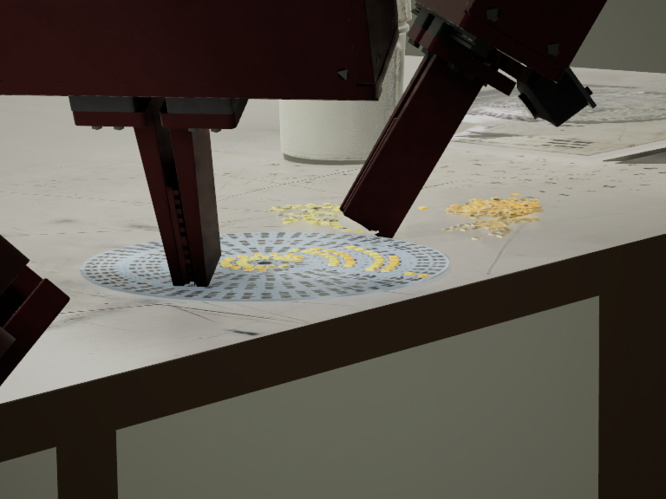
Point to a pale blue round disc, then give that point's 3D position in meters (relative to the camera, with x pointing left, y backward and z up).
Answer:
(394,262), at (-0.023, -0.982, -0.005)

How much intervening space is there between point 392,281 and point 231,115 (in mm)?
101

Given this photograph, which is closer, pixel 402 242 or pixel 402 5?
pixel 402 242

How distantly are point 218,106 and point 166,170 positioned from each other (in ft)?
0.15

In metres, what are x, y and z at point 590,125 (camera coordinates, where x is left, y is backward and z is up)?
(-0.135, -1.371, 0.065)

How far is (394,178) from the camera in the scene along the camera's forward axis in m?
1.05

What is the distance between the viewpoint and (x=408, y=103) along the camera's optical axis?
40.98 inches

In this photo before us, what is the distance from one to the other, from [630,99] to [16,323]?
3.250ft

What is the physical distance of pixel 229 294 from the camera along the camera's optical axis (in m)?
0.93

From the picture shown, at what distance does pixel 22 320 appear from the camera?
20.62 inches

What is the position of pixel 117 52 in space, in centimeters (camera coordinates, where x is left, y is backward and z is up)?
(7.3, -88.0, 6.6)

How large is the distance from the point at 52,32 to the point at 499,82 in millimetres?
214

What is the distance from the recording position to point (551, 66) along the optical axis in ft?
3.19

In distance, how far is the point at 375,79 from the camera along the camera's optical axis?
866 millimetres

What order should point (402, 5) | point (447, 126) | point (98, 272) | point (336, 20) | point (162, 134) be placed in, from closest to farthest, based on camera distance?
point (336, 20)
point (162, 134)
point (98, 272)
point (447, 126)
point (402, 5)

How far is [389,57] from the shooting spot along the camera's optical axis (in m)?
0.89

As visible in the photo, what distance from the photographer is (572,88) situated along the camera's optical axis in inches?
41.19

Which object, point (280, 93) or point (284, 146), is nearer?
point (280, 93)
